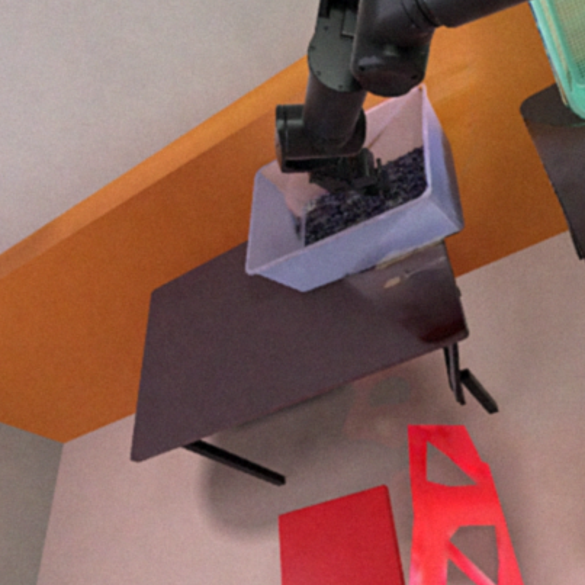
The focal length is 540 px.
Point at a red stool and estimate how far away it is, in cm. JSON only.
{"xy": [347, 559], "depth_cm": 109.9}
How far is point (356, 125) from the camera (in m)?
0.756
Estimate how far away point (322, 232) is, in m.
1.170
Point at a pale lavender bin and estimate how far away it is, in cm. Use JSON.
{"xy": [405, 221], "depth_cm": 97.7}
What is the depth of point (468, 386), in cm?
124.8
